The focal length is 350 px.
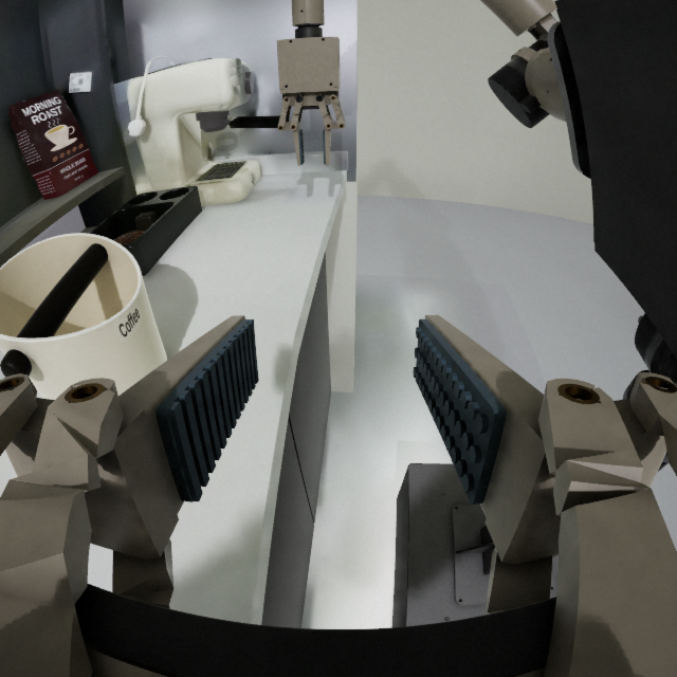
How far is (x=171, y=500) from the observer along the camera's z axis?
0.049 m

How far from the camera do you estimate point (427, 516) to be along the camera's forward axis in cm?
75.5

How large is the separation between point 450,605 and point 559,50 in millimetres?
937

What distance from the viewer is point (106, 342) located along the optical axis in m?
0.220

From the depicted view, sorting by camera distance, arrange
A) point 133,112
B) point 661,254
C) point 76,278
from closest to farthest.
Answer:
point 661,254, point 76,278, point 133,112

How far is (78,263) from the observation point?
25.0 cm

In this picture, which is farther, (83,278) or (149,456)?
(83,278)

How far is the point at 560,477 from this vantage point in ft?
0.085

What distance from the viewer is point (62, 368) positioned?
20.0 cm

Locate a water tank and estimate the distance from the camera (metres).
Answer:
(133, 161), 0.568 metres

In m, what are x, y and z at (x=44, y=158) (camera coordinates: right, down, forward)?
(-0.510, -0.313, 0.401)

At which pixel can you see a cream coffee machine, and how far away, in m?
(175, 151), 0.572 m

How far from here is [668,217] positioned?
0.160 metres

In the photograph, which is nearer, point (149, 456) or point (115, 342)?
point (149, 456)

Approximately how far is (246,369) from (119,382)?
21.9cm

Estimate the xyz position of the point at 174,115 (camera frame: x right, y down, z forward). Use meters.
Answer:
(-0.310, -0.419, 0.519)

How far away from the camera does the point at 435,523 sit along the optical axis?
741 millimetres

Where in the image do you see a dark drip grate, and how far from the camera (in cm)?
(220, 172), 66.4 cm

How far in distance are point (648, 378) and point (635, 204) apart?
0.277 m

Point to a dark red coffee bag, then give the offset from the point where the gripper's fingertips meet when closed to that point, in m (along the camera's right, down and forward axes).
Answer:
[51,165], offset (-0.503, -0.307, 0.315)

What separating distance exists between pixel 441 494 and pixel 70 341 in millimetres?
844
